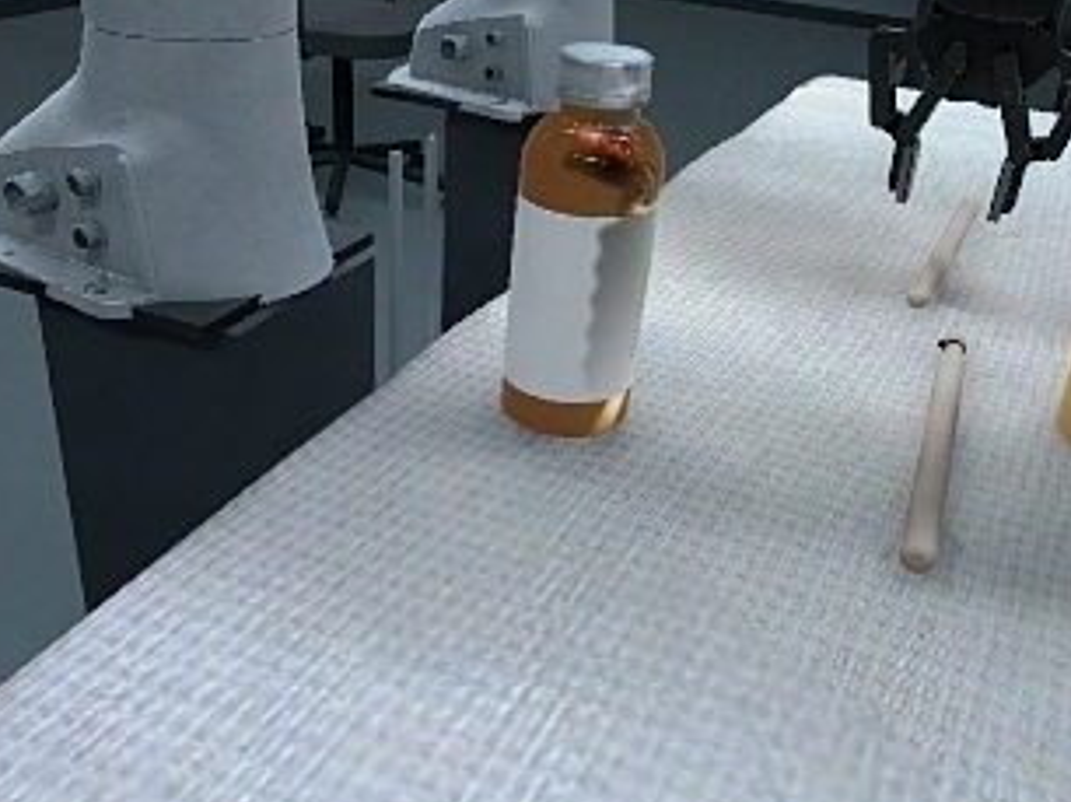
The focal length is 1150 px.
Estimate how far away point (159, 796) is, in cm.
33.8
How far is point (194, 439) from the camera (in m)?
0.660
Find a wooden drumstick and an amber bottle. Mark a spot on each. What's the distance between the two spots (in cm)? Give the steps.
Wooden drumstick: at (922, 506), depth ≈ 48.8 cm
Amber bottle: at (572, 390), depth ≈ 52.6 cm
Difference in the image plane ≈ 15.7 cm
Depth difference = 52.6 - 48.8 = 3.8 cm
Straight-line distance = √(difference in the image plane² + depth difference²) = √(15.7² + 3.8²) = 16.2 cm
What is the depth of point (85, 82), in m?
0.607
